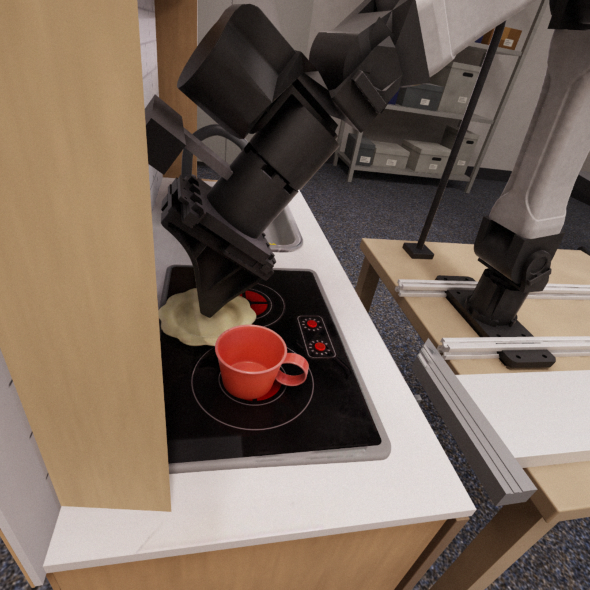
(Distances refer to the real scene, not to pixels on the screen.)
The straight-line distance between the spot at pixel column 75, row 56 and the spot at pixel column 375, row 416 is 30.2 cm.
The range from the camera to the red cup at pixel column 240, row 371 is 28.5 cm.
Seen from the camera, of the spot at pixel column 215, row 279 and the spot at pixel column 52, row 151 the further one is the spot at pixel column 215, row 279.
The spot at pixel column 204, row 412 and the spot at pixel column 146, row 264 differ in depth, and the closer of them is the spot at pixel column 146, row 264.
The estimated depth of the spot at pixel column 49, row 83 from the camera is 10.6 cm.
Depth-wise, of the spot at pixel column 375, row 416 and the spot at pixel column 75, row 56, the nearer is the spot at pixel column 75, row 56.
